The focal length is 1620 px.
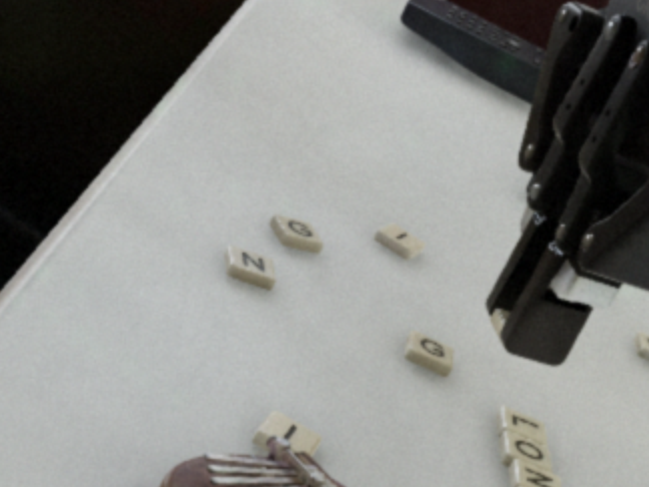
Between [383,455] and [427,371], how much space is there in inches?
3.17

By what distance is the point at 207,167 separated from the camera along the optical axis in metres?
0.720

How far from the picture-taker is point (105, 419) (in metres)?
0.504

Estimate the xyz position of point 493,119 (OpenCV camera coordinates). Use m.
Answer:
(0.103, -0.075, 0.986)

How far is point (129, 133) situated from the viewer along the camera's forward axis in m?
1.641

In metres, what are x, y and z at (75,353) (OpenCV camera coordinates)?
(-0.081, 0.036, 0.531)

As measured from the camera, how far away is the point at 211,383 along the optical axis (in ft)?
1.813

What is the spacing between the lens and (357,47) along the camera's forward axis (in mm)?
994

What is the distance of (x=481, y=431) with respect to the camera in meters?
0.609

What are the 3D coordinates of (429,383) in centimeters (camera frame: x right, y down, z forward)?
(4.1, 5.4, 62.6)

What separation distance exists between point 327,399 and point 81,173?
1133 millimetres

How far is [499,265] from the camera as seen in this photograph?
772 mm

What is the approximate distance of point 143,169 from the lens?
0.687 metres

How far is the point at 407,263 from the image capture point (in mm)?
724
